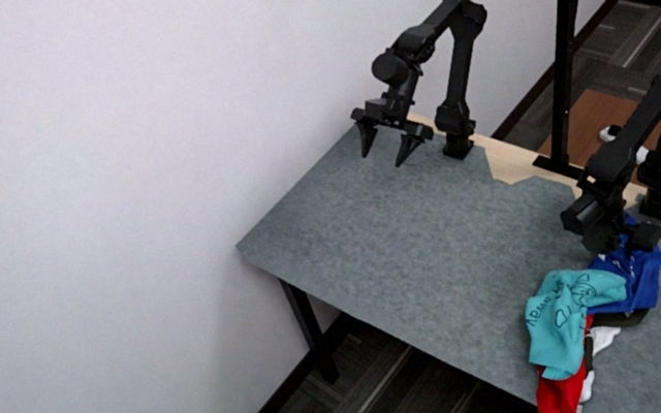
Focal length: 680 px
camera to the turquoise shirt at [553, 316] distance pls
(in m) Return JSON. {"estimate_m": 1.31}
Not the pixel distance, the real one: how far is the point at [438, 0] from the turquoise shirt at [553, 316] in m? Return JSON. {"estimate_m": 1.17}
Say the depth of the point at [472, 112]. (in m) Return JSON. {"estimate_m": 2.58}
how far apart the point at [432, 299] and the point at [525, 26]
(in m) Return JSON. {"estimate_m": 1.56}
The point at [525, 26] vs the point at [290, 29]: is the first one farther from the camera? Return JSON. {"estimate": true}
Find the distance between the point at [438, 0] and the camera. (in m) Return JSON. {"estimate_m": 2.11}
